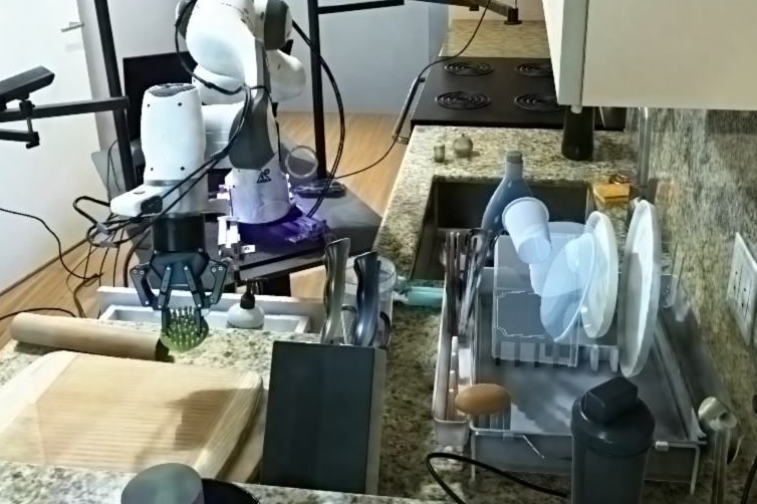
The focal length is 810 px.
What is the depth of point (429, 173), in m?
2.07
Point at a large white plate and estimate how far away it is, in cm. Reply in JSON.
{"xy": [640, 293], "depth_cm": 120.2}
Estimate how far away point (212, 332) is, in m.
1.42
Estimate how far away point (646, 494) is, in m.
1.05
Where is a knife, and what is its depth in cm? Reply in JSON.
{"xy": [365, 302], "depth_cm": 100.8}
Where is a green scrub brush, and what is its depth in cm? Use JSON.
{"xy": [183, 325], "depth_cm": 118.1}
